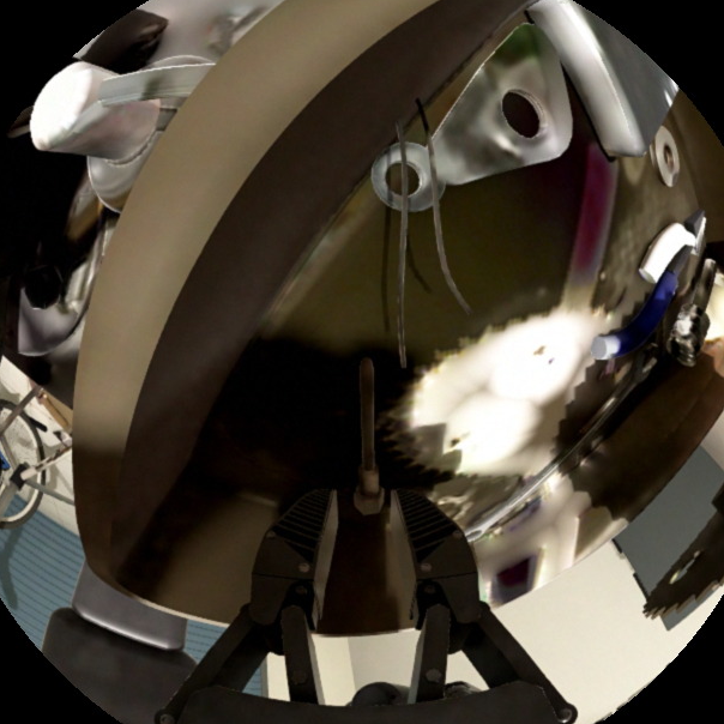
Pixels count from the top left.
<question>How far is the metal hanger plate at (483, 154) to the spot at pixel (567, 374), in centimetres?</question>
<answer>Close to 12.0 centimetres.</answer>
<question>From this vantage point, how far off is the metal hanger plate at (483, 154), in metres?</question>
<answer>Somewhere near 0.075 metres.</answer>
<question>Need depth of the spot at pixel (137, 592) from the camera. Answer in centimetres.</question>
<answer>About 6.6 centimetres from the camera.</answer>
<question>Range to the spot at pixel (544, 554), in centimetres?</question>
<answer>The spot at pixel (544, 554) sits about 17.1 centimetres away.</answer>
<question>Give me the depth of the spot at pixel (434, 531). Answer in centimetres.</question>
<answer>Estimated at 10.1 centimetres.</answer>
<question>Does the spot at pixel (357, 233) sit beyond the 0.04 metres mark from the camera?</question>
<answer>yes</answer>
